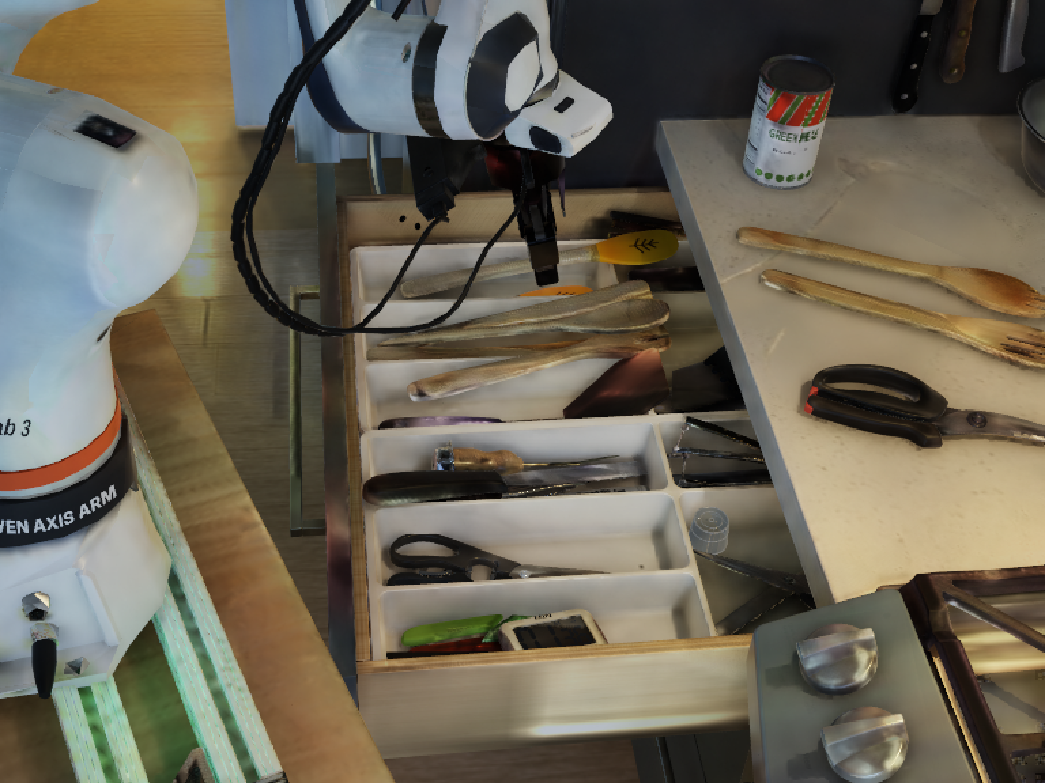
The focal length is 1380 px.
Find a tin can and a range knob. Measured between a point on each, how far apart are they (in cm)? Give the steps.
Tin can: at (785, 150), depth: about 138.3 cm
Range knob: at (832, 669), depth: about 94.5 cm
Offset in the image plane: about 43.4 cm
Depth offset = 138.3 - 94.5 = 43.8 cm
Total distance = sqrt(offset in the image plane^2 + depth offset^2) = sqrt(43.4^2 + 43.8^2) = 61.7 cm
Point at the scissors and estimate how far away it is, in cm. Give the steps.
Location: (920, 424)
Edges: (812, 380), (1009, 437)
Apparent size = sqrt((1009 - 812)^2 + (437 - 380)^2) = 205 px
Real size: about 16.9 cm
Depth = focal length * real size / apparent size = 1380 * 16.9 / 205 = 113.8 cm
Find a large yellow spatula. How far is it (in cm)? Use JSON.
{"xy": [638, 248], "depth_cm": 148.7}
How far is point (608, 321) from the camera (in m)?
1.40
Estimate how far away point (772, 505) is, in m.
1.27
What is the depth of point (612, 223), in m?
1.52
